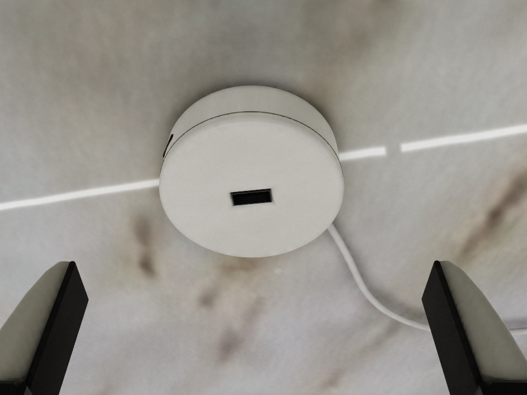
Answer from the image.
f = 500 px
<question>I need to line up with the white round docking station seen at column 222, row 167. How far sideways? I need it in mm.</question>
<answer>About 10 millimetres to the left, I think.</answer>
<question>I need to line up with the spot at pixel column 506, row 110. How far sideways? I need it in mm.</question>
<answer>About 84 millimetres to the right, I think.</answer>
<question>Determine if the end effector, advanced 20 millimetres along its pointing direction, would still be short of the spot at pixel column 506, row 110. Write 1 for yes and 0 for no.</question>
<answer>1</answer>
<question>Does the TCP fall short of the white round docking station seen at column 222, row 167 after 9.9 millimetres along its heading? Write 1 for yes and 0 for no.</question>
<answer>1</answer>
